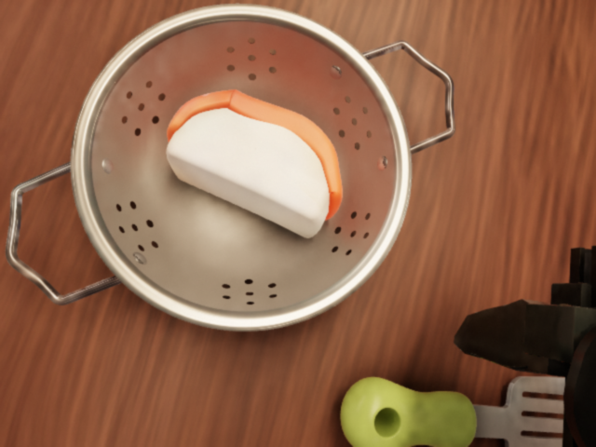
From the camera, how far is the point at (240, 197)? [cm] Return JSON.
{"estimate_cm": 13.9}
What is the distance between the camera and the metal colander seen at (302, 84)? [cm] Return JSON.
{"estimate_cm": 15.3}
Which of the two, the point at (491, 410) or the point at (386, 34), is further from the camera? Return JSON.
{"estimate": "point at (386, 34)"}
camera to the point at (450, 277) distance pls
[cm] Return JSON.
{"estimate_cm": 17.2}
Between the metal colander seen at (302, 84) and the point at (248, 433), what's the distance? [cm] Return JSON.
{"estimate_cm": 12.1}
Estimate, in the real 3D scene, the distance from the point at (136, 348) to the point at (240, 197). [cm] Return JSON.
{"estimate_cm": 6.5}
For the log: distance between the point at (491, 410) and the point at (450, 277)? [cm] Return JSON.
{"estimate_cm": 4.8}
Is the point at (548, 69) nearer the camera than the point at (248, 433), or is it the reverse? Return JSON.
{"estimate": "point at (248, 433)"}
